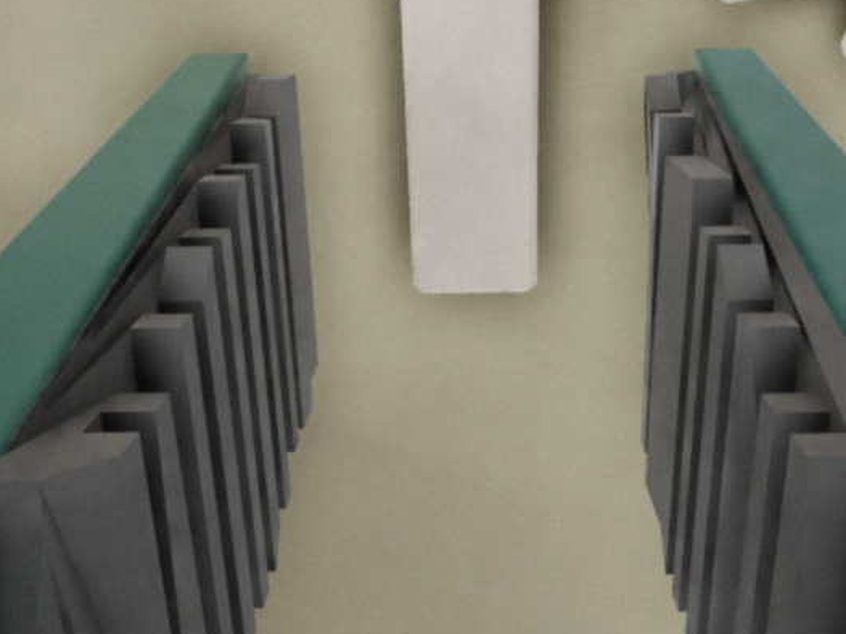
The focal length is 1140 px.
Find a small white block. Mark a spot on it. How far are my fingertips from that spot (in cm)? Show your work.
Where the fingertips would meet: pixel (472, 218), depth ≈ 8.1 cm
Small white block: pixel (467, 12), depth ≈ 8.6 cm
Ahead = object depth − fingertip depth = 8.6 − 8.1 = 0.5 cm
Right of the fingertips ≈ 0.0 cm
Down from the fingertips ≈ -1.5 cm
Distance = √(ahead² + right² + down²) = √(0.5² + 0.0² + (-1.5)²) = 1.6 cm
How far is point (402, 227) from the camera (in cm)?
9.9
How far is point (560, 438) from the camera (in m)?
0.109
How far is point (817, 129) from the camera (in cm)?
6.2
